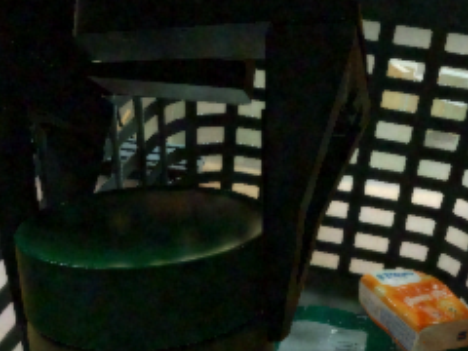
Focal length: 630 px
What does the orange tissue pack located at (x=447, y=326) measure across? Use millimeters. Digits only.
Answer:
77
